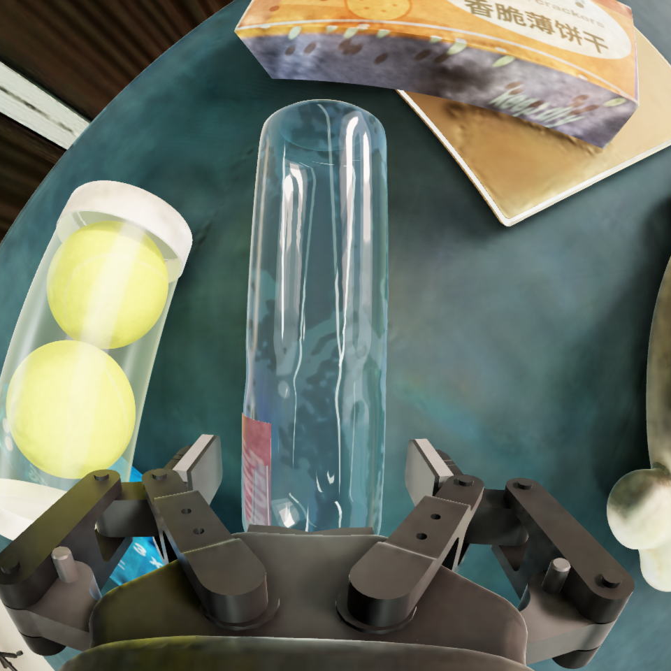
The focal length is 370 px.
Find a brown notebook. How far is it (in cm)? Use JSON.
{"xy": [509, 179], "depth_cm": 15.4}
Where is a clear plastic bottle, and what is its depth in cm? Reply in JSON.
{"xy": [316, 221], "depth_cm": 12.4}
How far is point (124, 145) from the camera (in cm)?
22.0
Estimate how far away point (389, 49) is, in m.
0.14
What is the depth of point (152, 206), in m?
0.14
